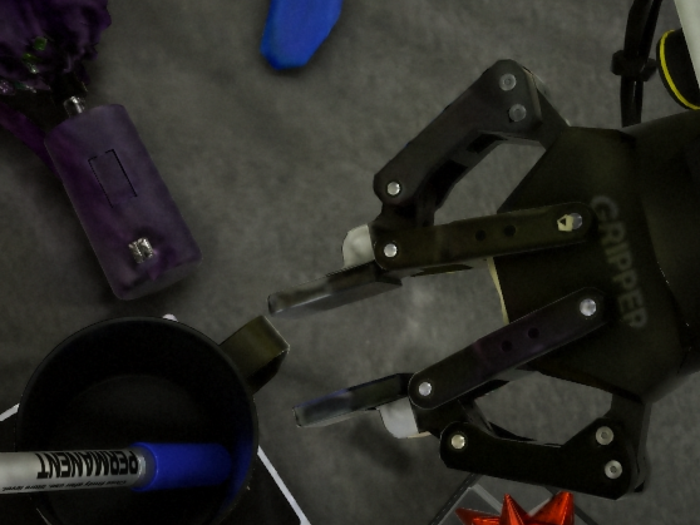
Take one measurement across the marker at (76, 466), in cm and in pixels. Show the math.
True size ≈ 1.2 cm
Edge pixels: (76, 451), (77, 488)
Size in pixels = √((77 − 76)² + (488 − 451)²) = 37 px
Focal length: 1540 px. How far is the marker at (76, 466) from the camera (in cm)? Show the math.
Depth = focal length × true size / size in pixels = 1540 × 1.2 / 37 = 49.9 cm
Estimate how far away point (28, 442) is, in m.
0.534
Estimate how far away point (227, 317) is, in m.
0.656
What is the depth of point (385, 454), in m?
0.651
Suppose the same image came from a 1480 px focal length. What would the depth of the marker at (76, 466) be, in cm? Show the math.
Depth = focal length × true size / size in pixels = 1480 × 1.2 / 37 = 48.0 cm
